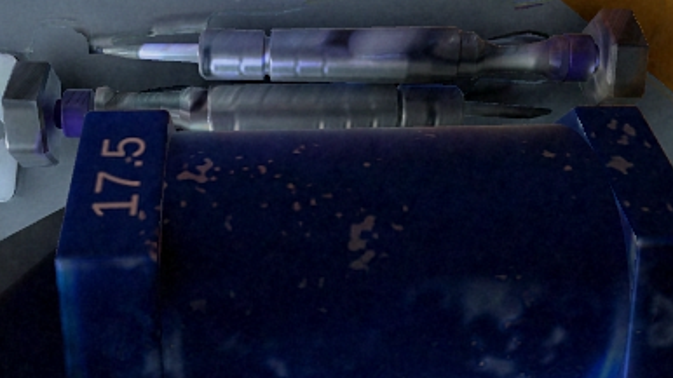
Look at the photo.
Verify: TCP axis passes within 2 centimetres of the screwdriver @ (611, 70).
nope

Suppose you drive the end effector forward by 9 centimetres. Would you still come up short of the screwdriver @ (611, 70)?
nope

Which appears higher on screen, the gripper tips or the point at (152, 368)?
the gripper tips

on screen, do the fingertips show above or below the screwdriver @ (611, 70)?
below

